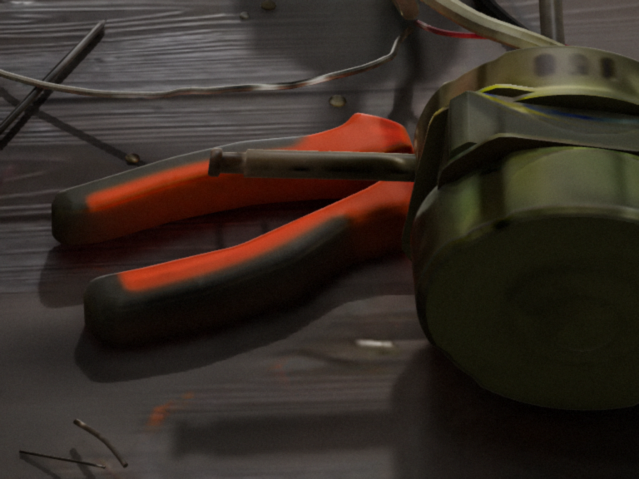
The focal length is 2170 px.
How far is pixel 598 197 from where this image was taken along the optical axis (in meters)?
0.657

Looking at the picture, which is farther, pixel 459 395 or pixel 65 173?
pixel 65 173

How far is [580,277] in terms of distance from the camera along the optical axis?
67.1 cm

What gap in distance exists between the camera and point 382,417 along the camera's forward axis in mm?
720

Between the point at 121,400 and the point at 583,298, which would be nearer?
the point at 583,298

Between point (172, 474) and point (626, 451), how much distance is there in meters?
0.149

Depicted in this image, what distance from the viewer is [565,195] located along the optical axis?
65.7 centimetres

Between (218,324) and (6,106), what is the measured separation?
0.147 metres

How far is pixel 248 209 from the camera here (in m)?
0.795

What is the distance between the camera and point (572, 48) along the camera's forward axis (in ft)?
2.313

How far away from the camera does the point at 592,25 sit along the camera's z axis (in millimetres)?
885

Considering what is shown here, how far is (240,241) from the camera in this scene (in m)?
0.782

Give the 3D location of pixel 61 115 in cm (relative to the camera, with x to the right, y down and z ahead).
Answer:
(-9.9, -4.8, 83.2)

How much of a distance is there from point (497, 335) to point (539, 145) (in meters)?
0.065

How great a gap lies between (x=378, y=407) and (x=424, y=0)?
155 millimetres

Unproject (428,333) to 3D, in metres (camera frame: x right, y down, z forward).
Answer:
(0.035, 0.030, 0.697)

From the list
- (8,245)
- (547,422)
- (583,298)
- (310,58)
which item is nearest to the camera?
(583,298)

